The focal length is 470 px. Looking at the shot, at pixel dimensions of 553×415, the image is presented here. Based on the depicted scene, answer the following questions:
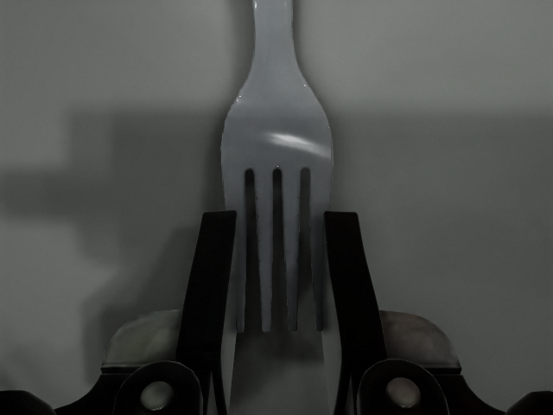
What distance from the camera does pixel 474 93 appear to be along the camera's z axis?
11.5 cm

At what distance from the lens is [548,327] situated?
0.132 meters

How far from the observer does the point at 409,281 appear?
128 mm

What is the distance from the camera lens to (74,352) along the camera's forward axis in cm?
13.4

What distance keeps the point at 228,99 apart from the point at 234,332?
5.6 centimetres

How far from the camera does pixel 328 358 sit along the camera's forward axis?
0.087 meters

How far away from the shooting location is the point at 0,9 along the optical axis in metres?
0.110

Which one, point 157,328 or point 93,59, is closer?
point 157,328

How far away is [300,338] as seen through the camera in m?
0.133

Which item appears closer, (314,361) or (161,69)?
(161,69)

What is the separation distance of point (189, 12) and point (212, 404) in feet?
0.281

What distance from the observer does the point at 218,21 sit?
0.364 feet

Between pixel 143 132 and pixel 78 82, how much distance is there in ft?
0.063

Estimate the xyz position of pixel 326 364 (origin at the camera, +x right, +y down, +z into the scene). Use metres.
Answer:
(0.010, 0.031, 0.091)

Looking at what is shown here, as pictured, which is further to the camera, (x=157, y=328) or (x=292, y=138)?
(x=292, y=138)

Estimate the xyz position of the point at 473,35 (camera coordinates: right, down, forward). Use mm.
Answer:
(47, -41, 112)

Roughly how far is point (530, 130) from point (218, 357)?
0.313ft
